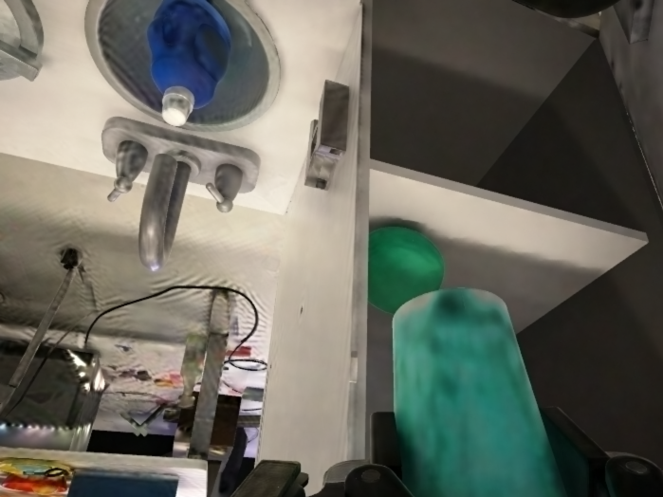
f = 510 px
In the pointing direction, the distance still to close between the jaws and the faucet handle seen at column 230, row 177 is 39.0 centimeters.
In the pointing direction, the distance still to close between the jaws and the blue bottle seen at column 189, row 48 is 29.1 centimeters.
In the pointing direction, the distance still to close between the jaws and the faucet spout is 26.3 centimeters.
